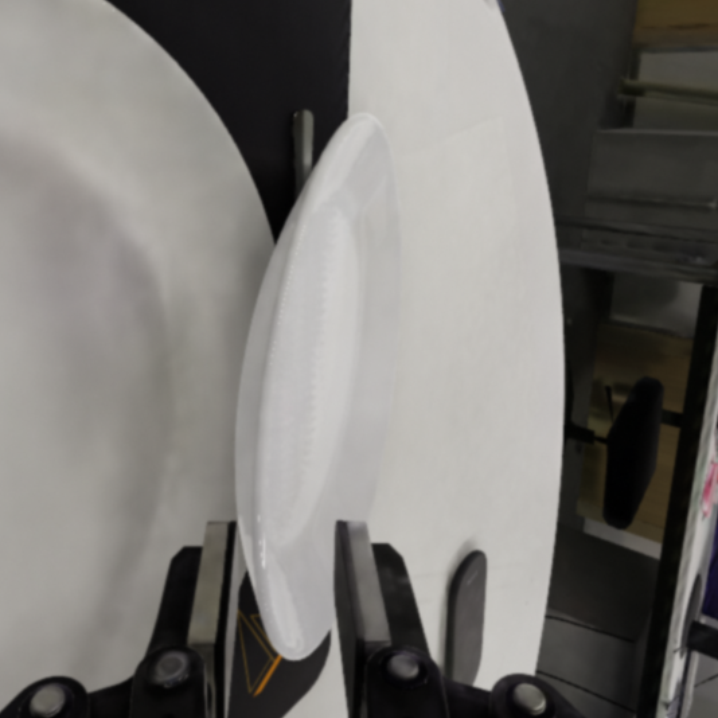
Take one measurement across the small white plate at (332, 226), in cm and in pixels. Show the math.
Actual span ≈ 16.3 cm
Edges: (278, 653), (355, 114)
Apparent span = √((355 - 278)² + (653 - 114)²) = 544 px
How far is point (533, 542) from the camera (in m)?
0.634
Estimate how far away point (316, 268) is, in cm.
25.2
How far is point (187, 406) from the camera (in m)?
0.229
